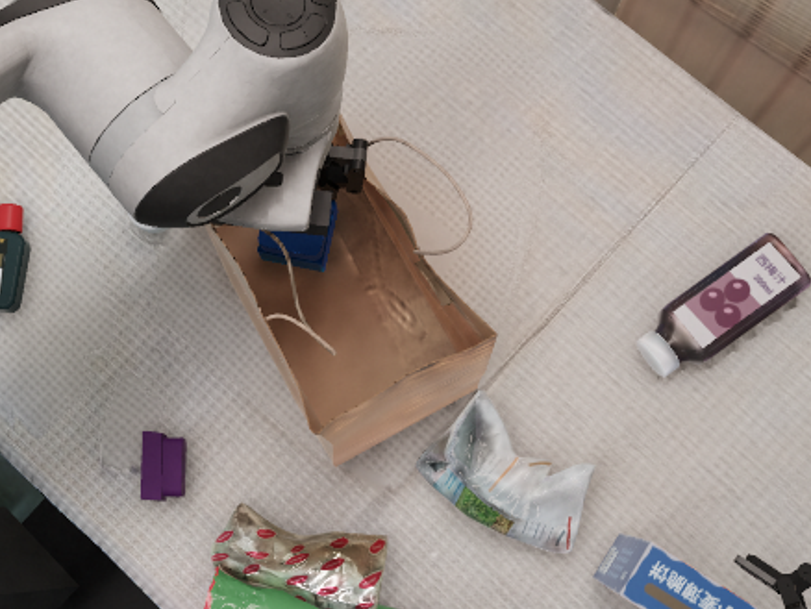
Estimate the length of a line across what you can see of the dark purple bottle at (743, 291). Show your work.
True size ≈ 14.1 cm
Edge pixels: (668, 346), (794, 255)
Apparent size = sqrt((794 - 668)^2 + (346 - 255)^2) = 155 px
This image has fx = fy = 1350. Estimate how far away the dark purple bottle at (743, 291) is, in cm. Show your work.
Distance = focal length * true size / apparent size = 1350 * 14.1 / 155 = 122.8 cm
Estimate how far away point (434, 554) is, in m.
1.245
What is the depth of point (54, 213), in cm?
134.7
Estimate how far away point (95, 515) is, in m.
1.279
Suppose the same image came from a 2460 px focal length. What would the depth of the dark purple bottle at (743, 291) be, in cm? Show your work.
Distance = focal length * true size / apparent size = 2460 * 14.1 / 155 = 223.8 cm
